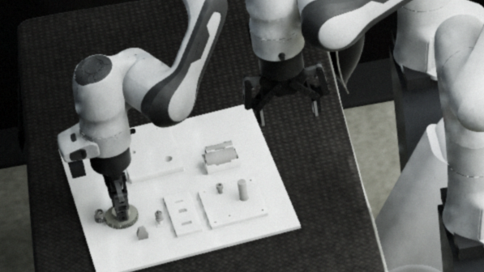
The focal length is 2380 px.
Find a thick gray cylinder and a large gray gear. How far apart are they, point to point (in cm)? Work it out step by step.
Thick gray cylinder: pixel (220, 154), depth: about 448.5 cm
Large gray gear: pixel (112, 223), depth: about 440.0 cm
Offset across the image: about 23.6 cm
Depth offset = 448.5 - 440.0 = 8.5 cm
Total distance = sqrt(offset across the image^2 + depth offset^2) = sqrt(23.6^2 + 8.5^2) = 25.1 cm
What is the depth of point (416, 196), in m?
4.55
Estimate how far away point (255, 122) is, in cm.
459.7
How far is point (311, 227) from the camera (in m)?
4.36
